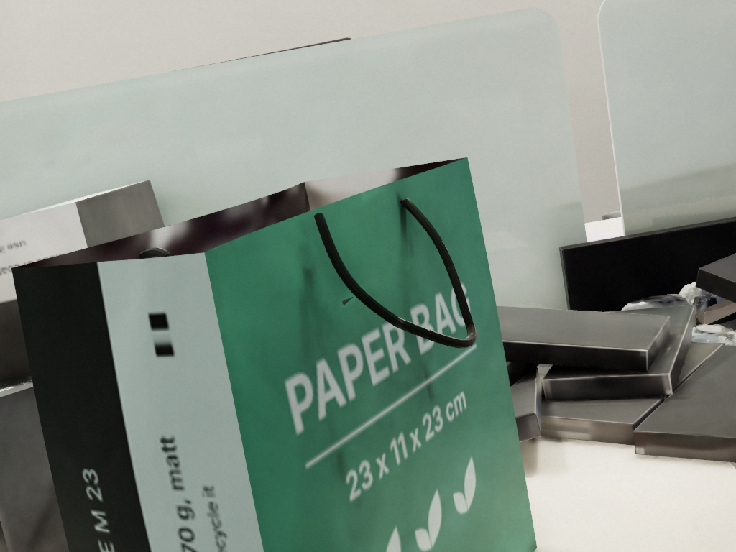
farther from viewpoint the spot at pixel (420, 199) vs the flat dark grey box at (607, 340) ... The flat dark grey box at (607, 340)
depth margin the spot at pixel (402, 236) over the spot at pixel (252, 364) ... 11 cm
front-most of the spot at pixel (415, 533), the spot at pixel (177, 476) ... The spot at pixel (177, 476)
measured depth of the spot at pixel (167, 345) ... 40 cm
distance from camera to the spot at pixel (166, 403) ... 41 cm
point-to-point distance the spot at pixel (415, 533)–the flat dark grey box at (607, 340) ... 35 cm
